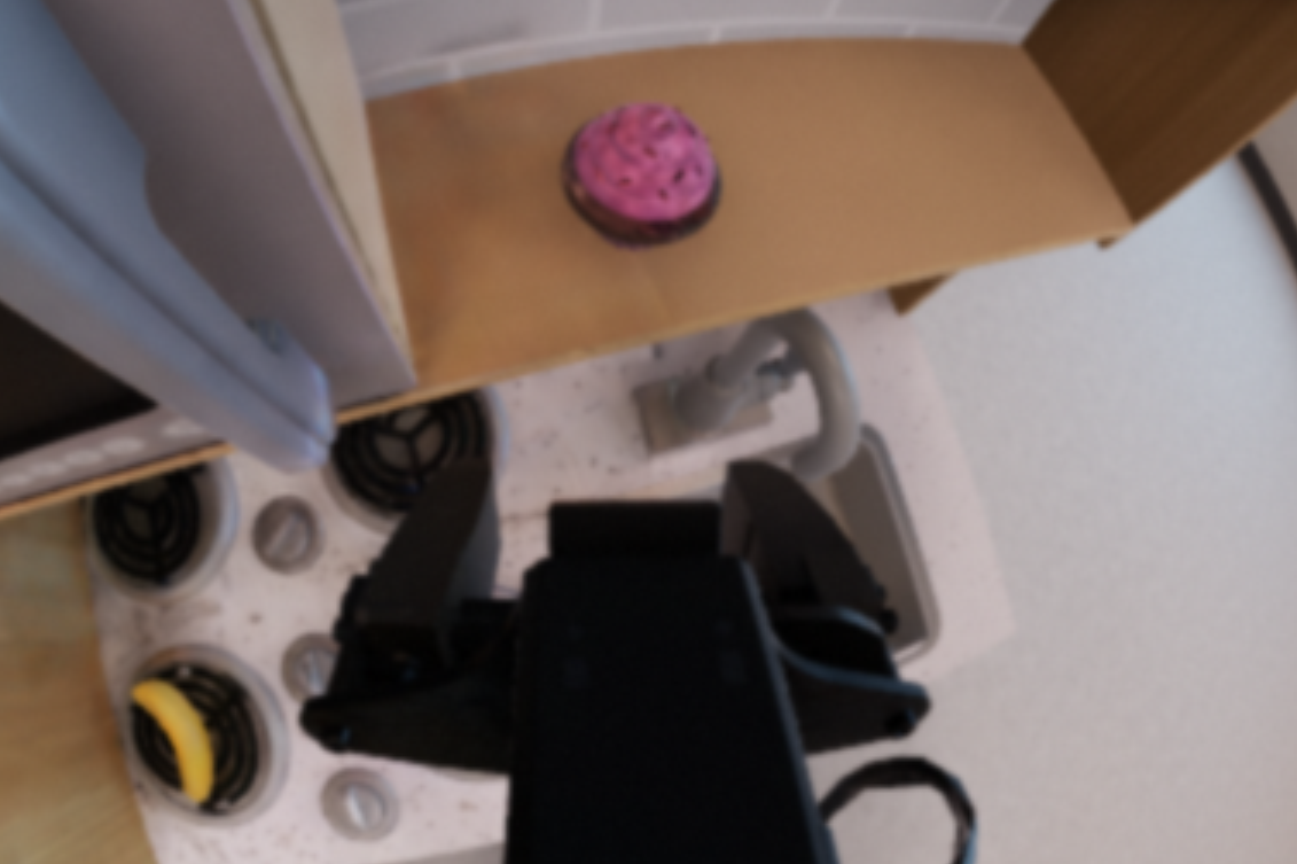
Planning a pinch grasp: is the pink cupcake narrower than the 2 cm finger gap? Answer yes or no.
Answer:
no
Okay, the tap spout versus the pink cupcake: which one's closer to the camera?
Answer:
the pink cupcake
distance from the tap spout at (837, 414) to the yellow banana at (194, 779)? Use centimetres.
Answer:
approximately 43.0 cm
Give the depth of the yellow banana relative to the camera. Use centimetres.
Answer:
approximately 33.0 cm
